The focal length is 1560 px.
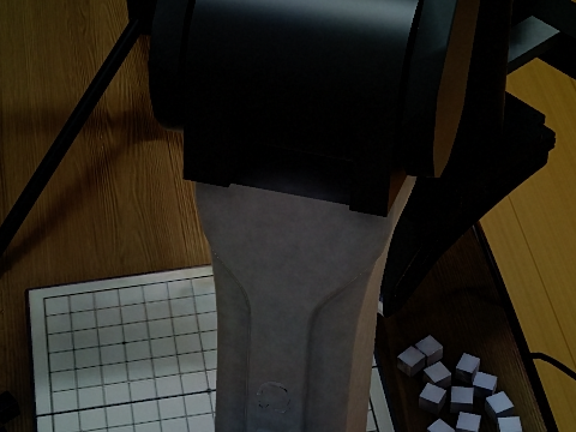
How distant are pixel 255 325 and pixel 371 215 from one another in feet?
0.197

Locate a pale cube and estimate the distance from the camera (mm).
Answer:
(461, 394), 842 mm

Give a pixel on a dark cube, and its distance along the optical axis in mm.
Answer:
(4, 409), 842 mm

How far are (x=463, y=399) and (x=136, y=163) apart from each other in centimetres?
27.9

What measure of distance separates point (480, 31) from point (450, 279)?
217 mm

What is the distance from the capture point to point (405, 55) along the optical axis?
0.454 m

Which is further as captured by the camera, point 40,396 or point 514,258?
point 514,258

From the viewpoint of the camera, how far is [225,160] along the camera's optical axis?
1.583 ft

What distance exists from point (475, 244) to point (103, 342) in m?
0.232

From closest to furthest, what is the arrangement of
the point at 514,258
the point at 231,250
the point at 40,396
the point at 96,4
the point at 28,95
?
the point at 231,250 → the point at 40,396 → the point at 28,95 → the point at 96,4 → the point at 514,258

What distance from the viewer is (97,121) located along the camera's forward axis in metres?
1.024

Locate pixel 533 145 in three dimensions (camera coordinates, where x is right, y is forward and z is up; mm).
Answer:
(127, 806, 36)

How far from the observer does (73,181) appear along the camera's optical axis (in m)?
0.983

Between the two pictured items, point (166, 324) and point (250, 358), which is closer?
point (250, 358)

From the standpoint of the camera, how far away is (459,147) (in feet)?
2.571

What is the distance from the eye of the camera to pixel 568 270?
6.382ft

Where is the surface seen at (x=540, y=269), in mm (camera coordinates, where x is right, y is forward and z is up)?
(316, 1948, -67)

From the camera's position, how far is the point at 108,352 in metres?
0.862

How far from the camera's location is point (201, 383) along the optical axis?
0.844 metres
